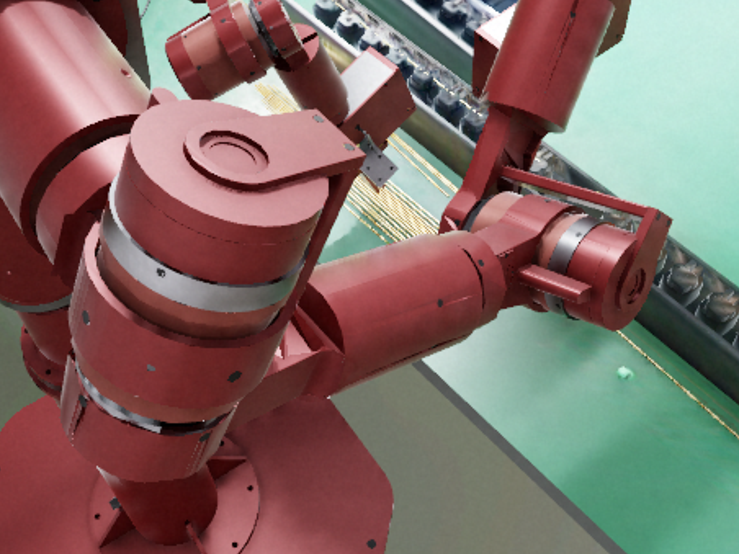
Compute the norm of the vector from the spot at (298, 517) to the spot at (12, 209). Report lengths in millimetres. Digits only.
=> 1030
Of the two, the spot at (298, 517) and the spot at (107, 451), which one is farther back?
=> spot at (298, 517)
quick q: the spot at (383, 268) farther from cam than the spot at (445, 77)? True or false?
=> false
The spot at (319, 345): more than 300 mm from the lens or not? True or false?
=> true
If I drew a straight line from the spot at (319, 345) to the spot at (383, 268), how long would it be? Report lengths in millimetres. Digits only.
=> 66
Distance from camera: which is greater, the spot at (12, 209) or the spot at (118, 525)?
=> spot at (118, 525)
